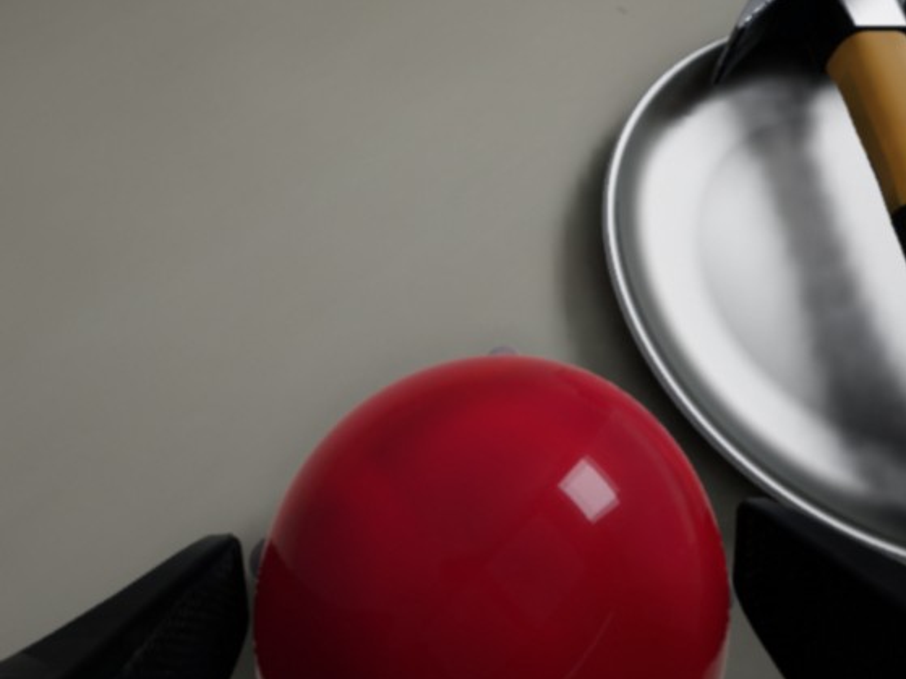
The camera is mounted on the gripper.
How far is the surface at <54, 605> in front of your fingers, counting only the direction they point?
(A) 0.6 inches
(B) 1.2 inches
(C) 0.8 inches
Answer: (B)
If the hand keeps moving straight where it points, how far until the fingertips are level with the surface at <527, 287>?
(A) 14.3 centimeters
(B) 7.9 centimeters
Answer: (B)
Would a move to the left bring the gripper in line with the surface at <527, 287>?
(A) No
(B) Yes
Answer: (A)
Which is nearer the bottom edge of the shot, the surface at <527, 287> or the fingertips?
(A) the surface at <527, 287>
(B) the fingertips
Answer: (B)
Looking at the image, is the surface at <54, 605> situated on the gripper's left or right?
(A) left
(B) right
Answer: (A)
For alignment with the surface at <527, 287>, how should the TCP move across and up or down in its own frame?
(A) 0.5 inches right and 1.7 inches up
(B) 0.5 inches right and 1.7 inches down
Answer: (A)
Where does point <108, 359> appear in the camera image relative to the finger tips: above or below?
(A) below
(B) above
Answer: (B)
